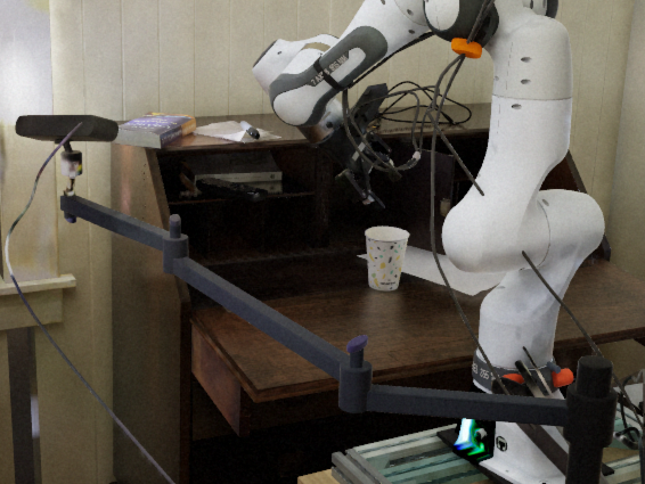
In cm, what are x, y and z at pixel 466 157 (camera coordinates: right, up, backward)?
(35.8, 21.0, -272.2)

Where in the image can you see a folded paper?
[229,129]

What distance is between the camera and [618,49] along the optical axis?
9.701 feet

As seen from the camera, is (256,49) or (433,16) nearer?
(433,16)

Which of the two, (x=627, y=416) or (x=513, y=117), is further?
(x=627, y=416)

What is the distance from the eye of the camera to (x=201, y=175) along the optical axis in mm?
2368

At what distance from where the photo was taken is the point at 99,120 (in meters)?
1.449

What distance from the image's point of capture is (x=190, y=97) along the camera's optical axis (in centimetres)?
248.7

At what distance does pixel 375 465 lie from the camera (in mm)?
1600

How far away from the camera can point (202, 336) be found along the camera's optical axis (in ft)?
6.542

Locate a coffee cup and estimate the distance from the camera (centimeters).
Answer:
[392, 255], 216.3 centimeters

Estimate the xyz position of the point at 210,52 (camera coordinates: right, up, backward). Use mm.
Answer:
(-253, 427, -2475)

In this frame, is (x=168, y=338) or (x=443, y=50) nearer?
(x=168, y=338)

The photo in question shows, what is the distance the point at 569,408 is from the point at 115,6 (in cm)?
161.7

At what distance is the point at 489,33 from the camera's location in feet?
4.835

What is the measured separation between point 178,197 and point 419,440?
84.1 cm

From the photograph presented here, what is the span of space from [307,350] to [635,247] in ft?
6.896

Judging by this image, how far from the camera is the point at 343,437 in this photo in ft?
7.519

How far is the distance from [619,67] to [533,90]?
1.623m
